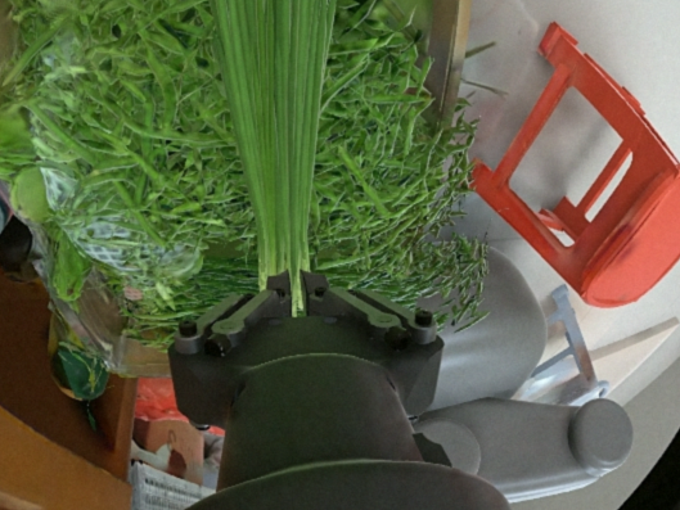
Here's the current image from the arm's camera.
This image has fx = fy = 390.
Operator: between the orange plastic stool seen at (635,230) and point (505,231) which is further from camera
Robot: point (505,231)
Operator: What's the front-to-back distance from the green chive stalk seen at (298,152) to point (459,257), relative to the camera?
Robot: 23.5 cm
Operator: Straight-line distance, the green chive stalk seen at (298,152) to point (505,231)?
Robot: 70.0 cm
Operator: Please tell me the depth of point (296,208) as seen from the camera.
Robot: 19.3 cm
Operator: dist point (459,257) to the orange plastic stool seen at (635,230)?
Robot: 21.6 cm
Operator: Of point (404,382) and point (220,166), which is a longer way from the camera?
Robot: point (220,166)
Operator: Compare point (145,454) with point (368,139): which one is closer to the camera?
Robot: point (368,139)
